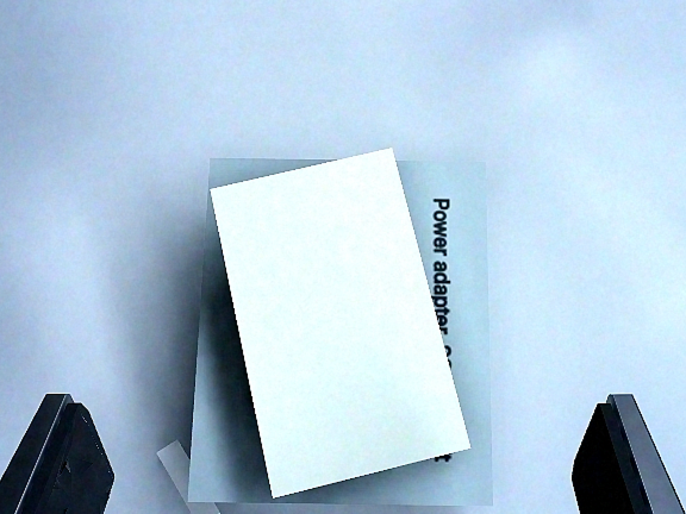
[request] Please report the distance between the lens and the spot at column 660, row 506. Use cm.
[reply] 9.6 centimeters
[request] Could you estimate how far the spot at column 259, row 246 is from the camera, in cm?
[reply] 17.1 centimeters
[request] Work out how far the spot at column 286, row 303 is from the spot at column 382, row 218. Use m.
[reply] 0.033 meters
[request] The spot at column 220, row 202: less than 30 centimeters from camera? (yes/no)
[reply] yes
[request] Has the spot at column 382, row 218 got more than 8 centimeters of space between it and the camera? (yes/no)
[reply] yes
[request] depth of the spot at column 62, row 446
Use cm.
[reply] 10.8 centimeters
